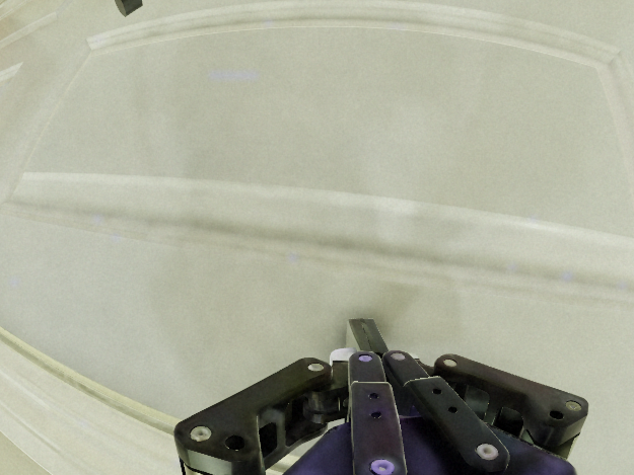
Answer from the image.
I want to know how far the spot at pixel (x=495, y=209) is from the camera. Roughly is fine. 7 in.
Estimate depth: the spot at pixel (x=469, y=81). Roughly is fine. 9 in.
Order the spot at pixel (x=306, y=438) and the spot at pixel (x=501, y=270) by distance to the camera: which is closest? The spot at pixel (x=306, y=438).
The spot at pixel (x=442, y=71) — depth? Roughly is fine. 9 in.
